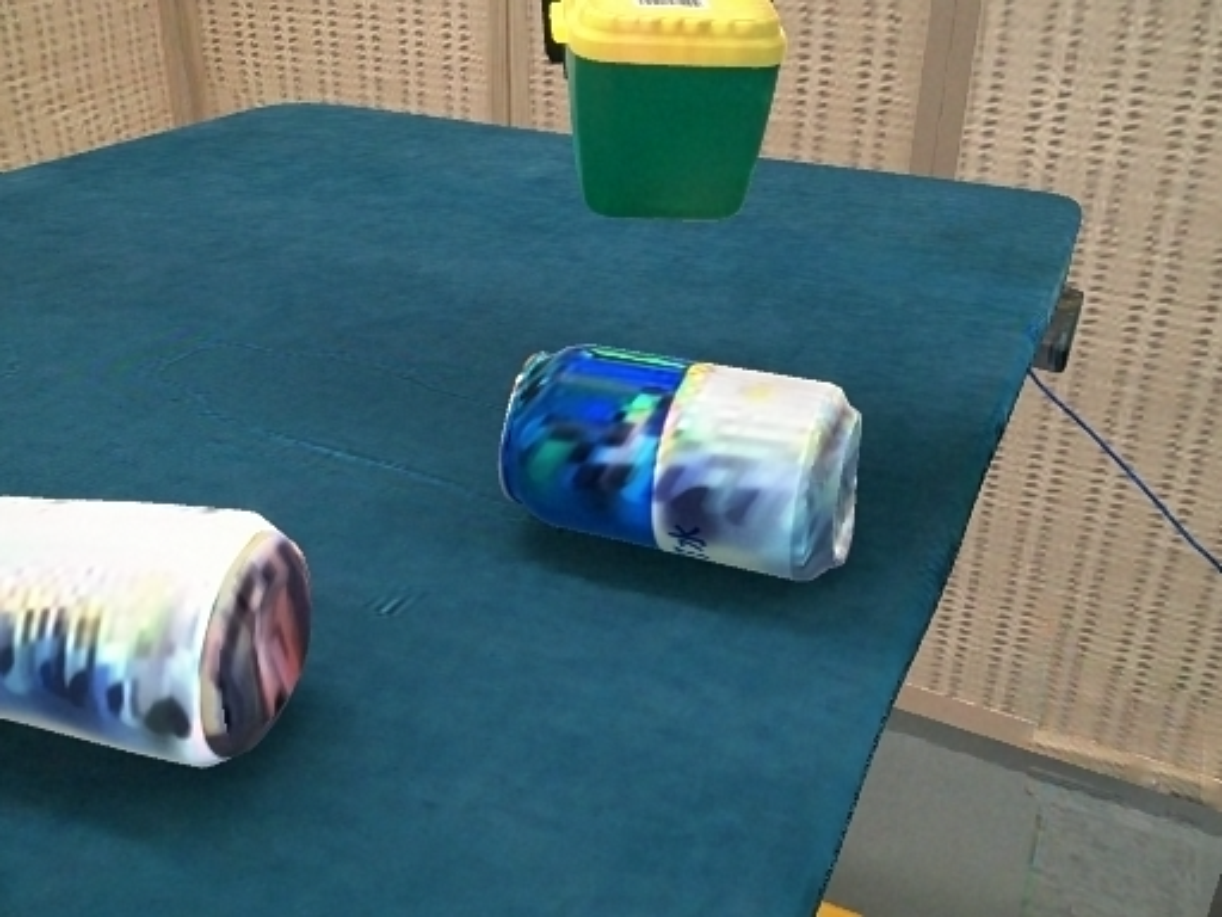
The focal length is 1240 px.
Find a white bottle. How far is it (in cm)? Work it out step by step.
Position in the image: (213, 593)
Endpoints: (146, 754), (158, 503)
Apparent size = √((158 − 146)² + (754 − 503)²) = 251 px
Actual size ≈ 6.3 cm
Depth = focal length × actual size ÷ apparent size = 1240 × 6.3 ÷ 251 = 31.1 cm
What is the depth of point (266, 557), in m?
0.32
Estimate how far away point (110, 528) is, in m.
0.31
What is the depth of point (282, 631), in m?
0.34
